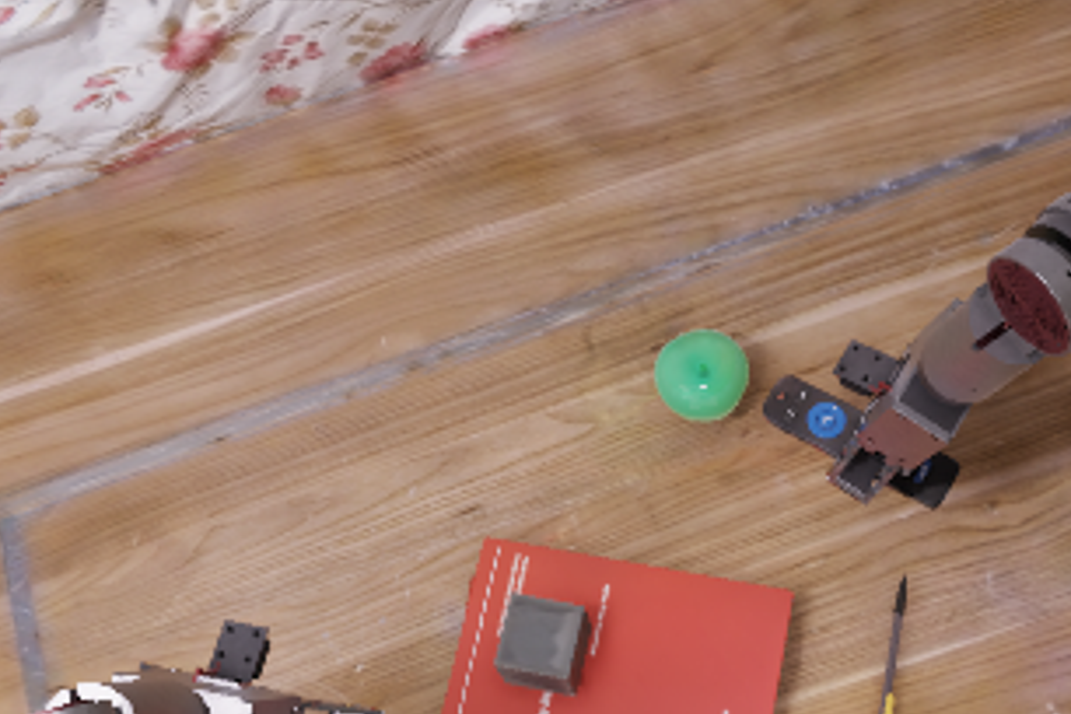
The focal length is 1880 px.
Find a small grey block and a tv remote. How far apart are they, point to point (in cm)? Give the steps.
Small grey block: pixel (540, 649), depth ≈ 132.7 cm
Tv remote: pixel (799, 397), depth ≈ 131.3 cm
Offset across the image ≈ 25.5 cm
Depth offset = 132.7 - 131.3 = 1.4 cm
Distance = sqrt(offset across the image^2 + depth offset^2) = sqrt(25.5^2 + 1.4^2) = 25.5 cm
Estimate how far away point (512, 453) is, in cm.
149.0
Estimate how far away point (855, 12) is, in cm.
161.6
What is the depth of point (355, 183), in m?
1.609
